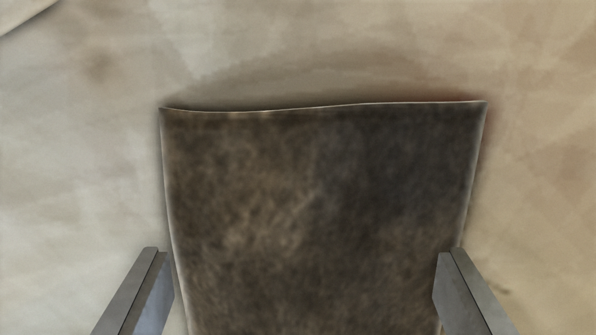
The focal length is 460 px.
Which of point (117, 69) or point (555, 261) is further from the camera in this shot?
point (555, 261)

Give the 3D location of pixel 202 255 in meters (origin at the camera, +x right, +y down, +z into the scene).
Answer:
(-0.031, 0.028, 0.147)

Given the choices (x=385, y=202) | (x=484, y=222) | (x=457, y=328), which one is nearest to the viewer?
(x=457, y=328)

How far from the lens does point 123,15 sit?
0.127 m

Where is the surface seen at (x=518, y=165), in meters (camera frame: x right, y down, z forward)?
(0.073, -0.001, 0.152)

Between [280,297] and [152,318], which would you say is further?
[280,297]

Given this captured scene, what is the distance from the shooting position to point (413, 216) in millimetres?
146

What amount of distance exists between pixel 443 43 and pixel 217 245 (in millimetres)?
92

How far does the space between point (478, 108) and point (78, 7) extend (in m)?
0.117

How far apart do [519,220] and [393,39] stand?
0.081 m

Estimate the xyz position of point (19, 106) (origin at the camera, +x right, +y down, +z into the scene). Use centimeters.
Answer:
(-8.4, -1.8, 13.8)

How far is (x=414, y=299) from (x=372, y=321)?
0.017 metres

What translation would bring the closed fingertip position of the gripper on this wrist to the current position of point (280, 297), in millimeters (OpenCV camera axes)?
(-7, 10, 11)

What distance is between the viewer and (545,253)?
168 mm

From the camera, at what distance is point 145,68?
0.134 metres

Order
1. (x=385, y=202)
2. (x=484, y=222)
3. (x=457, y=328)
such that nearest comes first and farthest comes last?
(x=457, y=328), (x=385, y=202), (x=484, y=222)

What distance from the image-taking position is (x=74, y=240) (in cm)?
15.9

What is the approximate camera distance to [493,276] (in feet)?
0.563

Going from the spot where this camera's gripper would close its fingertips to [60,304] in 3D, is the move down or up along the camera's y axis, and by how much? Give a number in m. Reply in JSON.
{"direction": "down", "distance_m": 0.019}

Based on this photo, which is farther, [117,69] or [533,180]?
[533,180]

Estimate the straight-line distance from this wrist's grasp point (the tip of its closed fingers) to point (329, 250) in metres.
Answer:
0.012

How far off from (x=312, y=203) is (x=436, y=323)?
78mm

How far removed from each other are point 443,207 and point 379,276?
31 mm

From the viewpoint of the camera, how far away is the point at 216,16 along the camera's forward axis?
0.421ft

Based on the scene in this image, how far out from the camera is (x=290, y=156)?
0.435ft

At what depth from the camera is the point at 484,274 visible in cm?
17.1

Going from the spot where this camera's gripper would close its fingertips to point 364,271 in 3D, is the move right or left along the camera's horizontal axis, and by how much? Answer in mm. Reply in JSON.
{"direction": "right", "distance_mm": 20}
